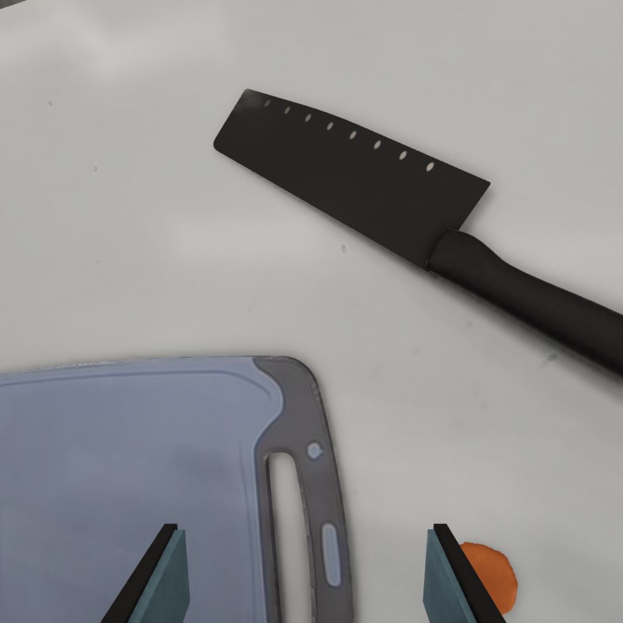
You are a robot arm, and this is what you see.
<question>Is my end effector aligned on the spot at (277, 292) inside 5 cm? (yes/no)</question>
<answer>no</answer>
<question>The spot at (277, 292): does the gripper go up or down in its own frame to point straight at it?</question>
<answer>up</answer>
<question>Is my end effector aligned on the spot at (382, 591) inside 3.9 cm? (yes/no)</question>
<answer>no</answer>
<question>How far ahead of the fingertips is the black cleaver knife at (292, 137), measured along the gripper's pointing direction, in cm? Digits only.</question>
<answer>12.7</answer>
